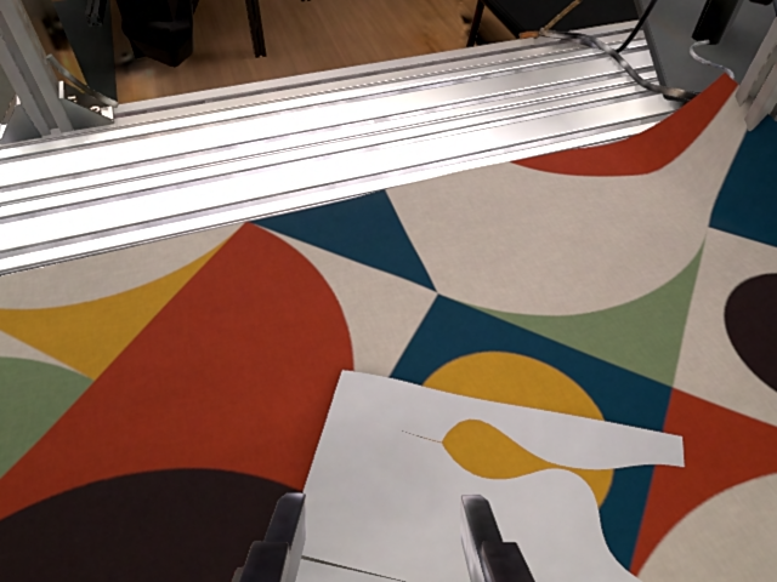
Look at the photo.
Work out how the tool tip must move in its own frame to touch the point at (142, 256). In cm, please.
left 18.4 cm, then up 7.5 cm, then forward 24.5 cm

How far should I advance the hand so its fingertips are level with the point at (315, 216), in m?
0.280 m

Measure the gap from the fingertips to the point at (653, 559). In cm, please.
18.3 cm

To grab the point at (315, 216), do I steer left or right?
left

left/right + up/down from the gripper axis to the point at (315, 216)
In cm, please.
left 5.8 cm, then up 10.5 cm

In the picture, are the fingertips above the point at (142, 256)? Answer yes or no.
no

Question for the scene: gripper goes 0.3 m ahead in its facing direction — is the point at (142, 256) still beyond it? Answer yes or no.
no

